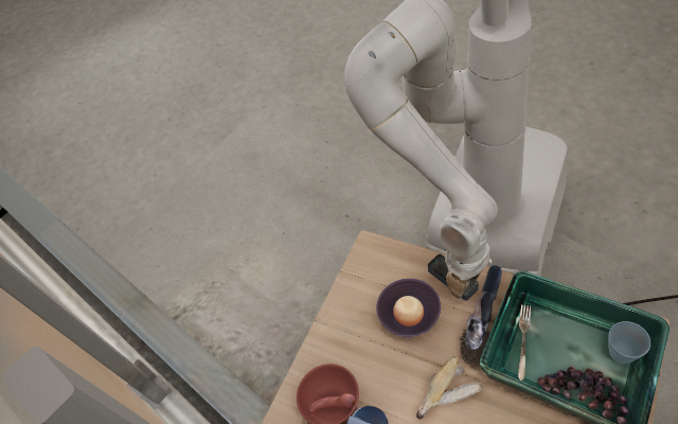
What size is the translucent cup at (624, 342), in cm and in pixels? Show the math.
Physical size ≈ 8.9 cm
Endpoints: (608, 342), (650, 342)
Apparent size = 650 - 608 = 42 px
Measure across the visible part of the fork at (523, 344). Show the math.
Physical size ≈ 17.6 cm
Endpoints: (523, 378), (525, 305)
Apparent size = √((525 - 523)² + (378 - 305)²) = 73 px
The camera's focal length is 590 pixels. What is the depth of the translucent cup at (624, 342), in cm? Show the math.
Distance = focal length · physical size / apparent size = 590 · 8.9 / 42 = 125.0 cm
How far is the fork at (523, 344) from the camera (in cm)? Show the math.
Distance = focal length · physical size / apparent size = 590 · 17.6 / 73 = 142.2 cm
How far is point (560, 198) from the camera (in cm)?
202.1
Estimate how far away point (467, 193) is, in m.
1.16
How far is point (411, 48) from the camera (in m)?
1.04
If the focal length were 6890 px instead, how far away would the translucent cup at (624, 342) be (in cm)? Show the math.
Distance = focal length · physical size / apparent size = 6890 · 8.9 / 42 = 1460.0 cm
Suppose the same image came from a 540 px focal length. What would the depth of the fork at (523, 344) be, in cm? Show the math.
Distance = focal length · physical size / apparent size = 540 · 17.6 / 73 = 130.2 cm
